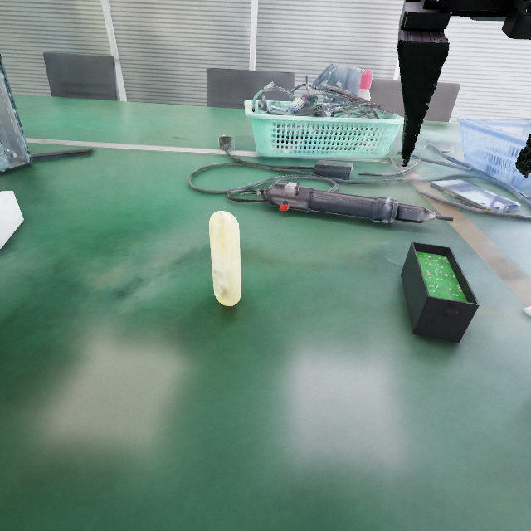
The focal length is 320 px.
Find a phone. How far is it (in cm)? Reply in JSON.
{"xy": [459, 190], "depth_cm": 60.9}
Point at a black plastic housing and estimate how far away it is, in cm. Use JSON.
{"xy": [435, 310], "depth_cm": 27.3}
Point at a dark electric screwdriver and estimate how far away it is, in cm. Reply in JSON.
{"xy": [281, 194], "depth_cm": 50.0}
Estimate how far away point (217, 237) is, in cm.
26.0
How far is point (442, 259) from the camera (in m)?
0.34
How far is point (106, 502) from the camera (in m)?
0.17
